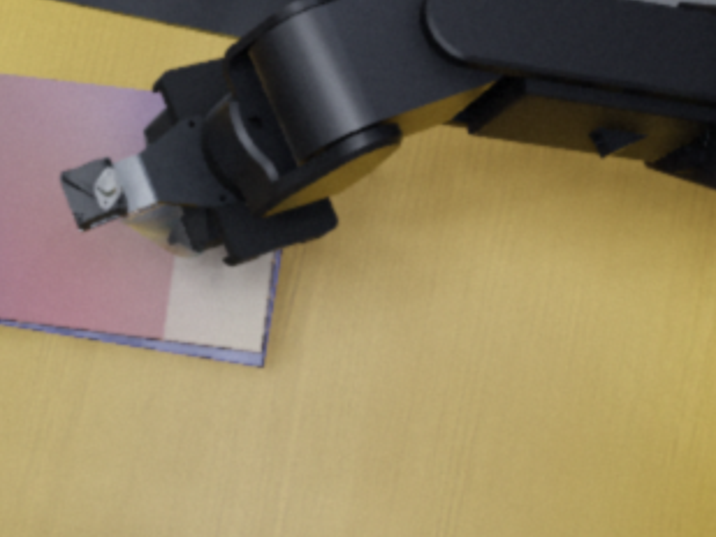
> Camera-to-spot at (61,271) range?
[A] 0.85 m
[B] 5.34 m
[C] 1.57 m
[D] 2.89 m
A
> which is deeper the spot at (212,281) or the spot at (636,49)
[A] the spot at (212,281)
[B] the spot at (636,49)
A
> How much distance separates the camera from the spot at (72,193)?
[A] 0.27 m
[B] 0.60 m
B
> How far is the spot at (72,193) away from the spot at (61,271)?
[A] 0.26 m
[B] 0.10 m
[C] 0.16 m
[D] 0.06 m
A
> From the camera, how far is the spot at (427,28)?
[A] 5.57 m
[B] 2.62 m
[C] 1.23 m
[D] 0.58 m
D
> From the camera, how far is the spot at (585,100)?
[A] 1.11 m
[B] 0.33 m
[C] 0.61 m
C
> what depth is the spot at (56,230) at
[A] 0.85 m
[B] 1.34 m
A
